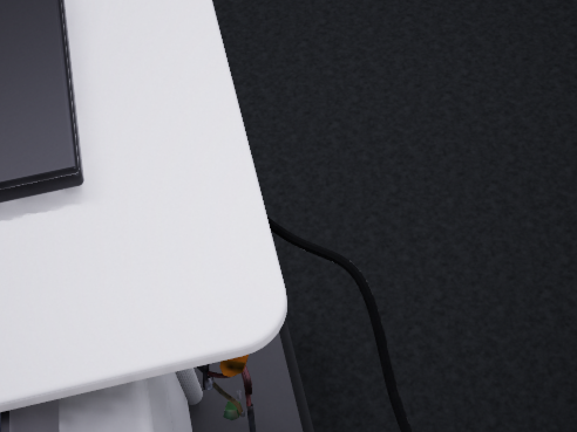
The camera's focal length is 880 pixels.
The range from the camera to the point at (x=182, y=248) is 0.493 m.
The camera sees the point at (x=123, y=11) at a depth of 0.604 m.
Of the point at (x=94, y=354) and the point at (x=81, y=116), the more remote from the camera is the point at (x=81, y=116).
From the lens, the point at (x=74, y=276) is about 0.487 m away.
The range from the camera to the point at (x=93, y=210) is 0.512 m.
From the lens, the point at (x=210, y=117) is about 0.546 m away.
